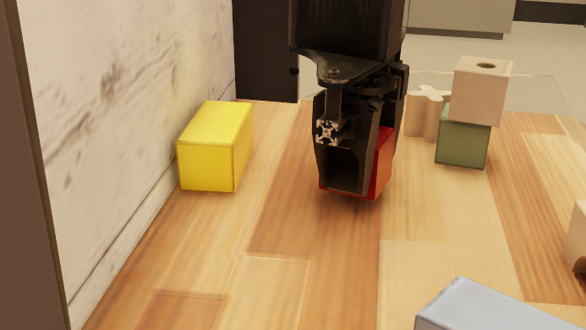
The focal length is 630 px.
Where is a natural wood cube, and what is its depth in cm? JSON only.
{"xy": [470, 89], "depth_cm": 33.9}
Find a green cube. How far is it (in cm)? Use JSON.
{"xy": [455, 151], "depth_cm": 36.0}
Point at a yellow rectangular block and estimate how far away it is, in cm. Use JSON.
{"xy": [224, 157], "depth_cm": 31.3}
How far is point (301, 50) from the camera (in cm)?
28.4
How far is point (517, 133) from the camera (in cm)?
41.7
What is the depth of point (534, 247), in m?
0.29
